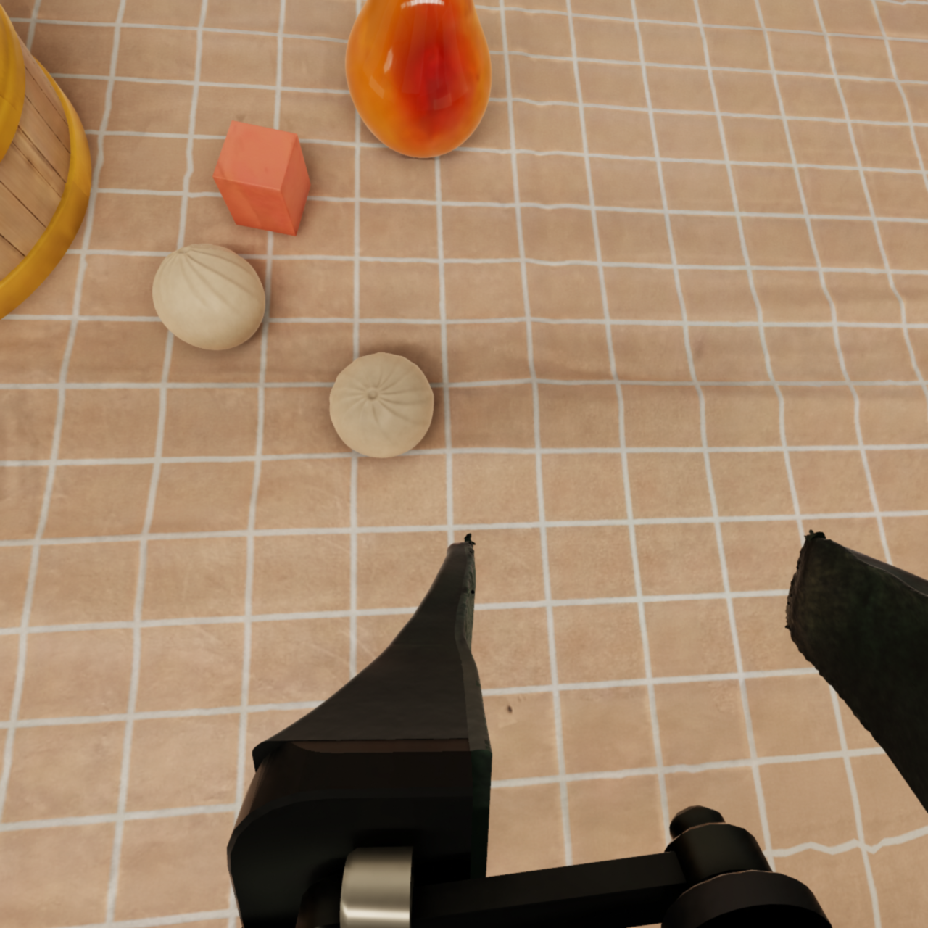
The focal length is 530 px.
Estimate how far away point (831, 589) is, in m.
0.11
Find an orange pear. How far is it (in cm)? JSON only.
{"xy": [407, 49], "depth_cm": 25.7}
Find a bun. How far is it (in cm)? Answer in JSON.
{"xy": [379, 415], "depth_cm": 24.2}
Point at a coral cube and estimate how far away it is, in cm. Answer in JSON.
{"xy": [267, 160], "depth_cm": 26.9}
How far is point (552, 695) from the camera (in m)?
0.25
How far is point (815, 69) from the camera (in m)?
0.37
